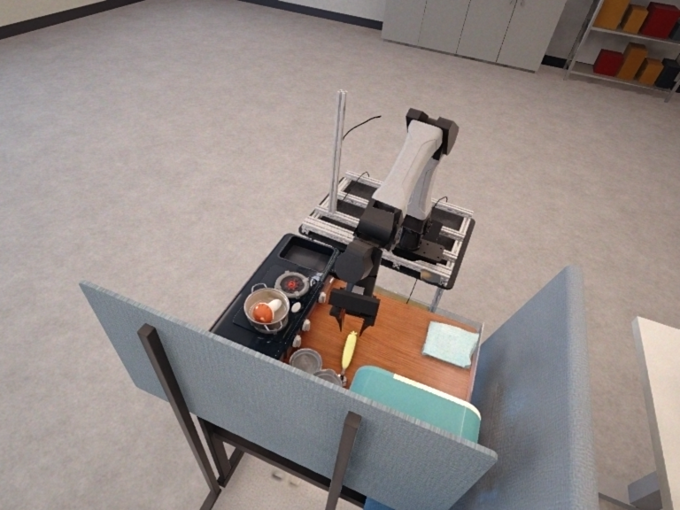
- the light teal folded towel at 451,338 ↔ the small spoon at 346,359 distance: 10.2 in
- depth of the small spoon at 346,359: 34.7 in
- point 112,302 distance to camera: 26.6 in
- point 494,453 vs the metal pot at 258,294 farther: the metal pot at 258,294
- camera-to-light teal folded towel at 451,338 distance: 37.4 in
